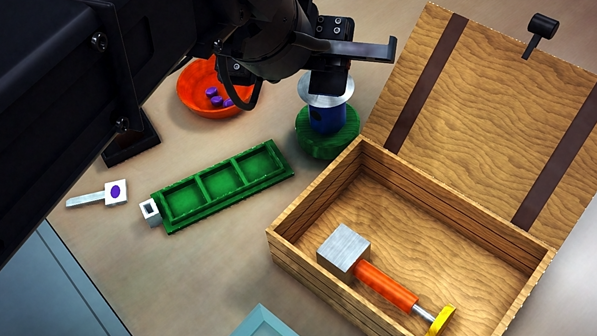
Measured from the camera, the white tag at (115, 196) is 592 millimeters away.
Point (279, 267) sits 536 millimeters from the camera.
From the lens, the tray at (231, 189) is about 589 millimeters away.
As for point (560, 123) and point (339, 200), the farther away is point (339, 200).
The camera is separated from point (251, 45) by 316 millimeters.
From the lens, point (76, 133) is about 176 millimeters away.
